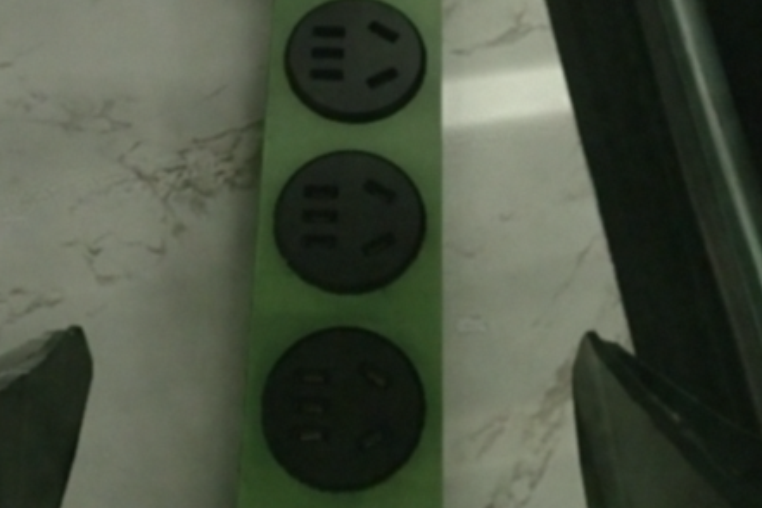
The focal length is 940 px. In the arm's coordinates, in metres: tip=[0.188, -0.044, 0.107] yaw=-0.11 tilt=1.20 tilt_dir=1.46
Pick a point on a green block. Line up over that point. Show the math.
Green block: at (330, 116)
Going straight down, the gripper lands at: (337, 405)
Error right in the image ≈ -0.004 m
Error up in the image ≈ 0.072 m
Image right, in the arm's axes = (cos(yaw), sin(yaw)) = (cos(-0.11), sin(-0.11)) = (0.994, -0.110)
Image up, in the arm's axes = (-sin(yaw), cos(yaw)) = (0.110, 0.994)
Move = error right · image right + error up · image up = -0.004 · (0.994, -0.110) + 0.072 · (0.110, 0.994) = (0.004, 0.072) m
Goal = tip + move = (0.188, -0.044) + (0.004, 0.072) = (0.192, 0.028) m
Distance to move = √(0.004² + 0.072²) = 0.072 m
Lined up already (within 0.02 m)? 0.072 ≥ 0.02, so no
